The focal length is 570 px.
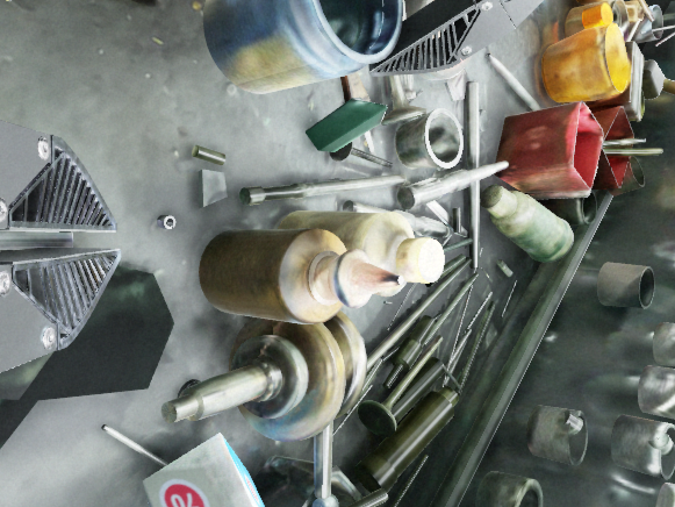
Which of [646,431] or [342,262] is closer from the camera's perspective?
[342,262]

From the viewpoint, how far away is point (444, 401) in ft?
1.729

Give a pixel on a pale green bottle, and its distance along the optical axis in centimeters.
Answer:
[515, 219], 61.9 centimeters

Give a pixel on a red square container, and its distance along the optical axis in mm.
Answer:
(567, 142), 593 mm

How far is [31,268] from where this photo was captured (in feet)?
0.443

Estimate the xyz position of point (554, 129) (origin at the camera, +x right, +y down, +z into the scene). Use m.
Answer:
(0.225, -0.128, 0.608)

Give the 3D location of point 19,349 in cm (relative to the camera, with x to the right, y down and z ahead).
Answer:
(-7.4, 2.2, 13.0)

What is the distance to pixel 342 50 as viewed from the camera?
0.899 feet

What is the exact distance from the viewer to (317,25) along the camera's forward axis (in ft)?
0.889

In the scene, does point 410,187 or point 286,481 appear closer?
point 286,481

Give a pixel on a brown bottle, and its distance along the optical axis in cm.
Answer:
(251, 286), 33.1 cm

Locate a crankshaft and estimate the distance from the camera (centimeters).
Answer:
(293, 365), 35.2 centimeters

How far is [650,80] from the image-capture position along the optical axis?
76.8 centimetres

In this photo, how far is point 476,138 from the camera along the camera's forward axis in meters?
0.598

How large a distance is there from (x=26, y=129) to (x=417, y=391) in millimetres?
448

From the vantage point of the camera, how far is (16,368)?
259 mm

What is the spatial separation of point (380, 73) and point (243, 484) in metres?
0.245

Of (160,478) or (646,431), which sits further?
(646,431)

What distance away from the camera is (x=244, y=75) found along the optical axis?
0.320m

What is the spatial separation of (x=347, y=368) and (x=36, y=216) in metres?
0.273

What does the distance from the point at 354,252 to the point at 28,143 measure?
19.6cm
